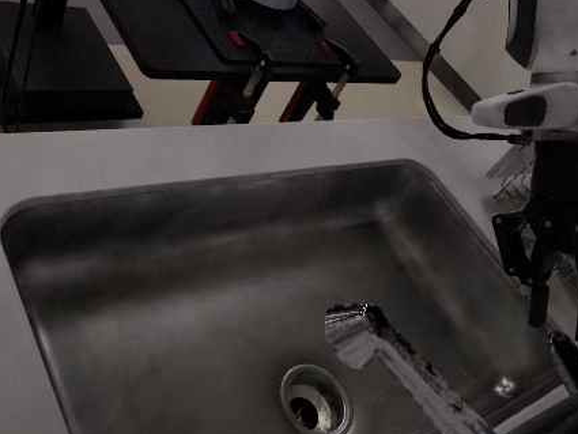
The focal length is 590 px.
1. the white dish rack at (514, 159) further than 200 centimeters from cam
No.
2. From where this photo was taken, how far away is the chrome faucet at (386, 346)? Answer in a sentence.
In camera coordinates, the chrome faucet at (386, 346) has a depth of 47.7 centimeters.
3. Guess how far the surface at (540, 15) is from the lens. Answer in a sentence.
From the viewpoint of this photo, the surface at (540, 15) is 49.4 centimeters away.
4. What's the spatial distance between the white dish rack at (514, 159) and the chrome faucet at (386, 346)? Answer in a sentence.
The segment joining the white dish rack at (514, 159) and the chrome faucet at (386, 346) has a length of 68.4 centimeters.
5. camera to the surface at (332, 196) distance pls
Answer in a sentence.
Along the camera's viewing axis, the surface at (332, 196) is 99.6 centimeters out.
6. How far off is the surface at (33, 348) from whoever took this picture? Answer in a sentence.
Seen from the camera, the surface at (33, 348) lies at a depth of 51.5 centimeters.
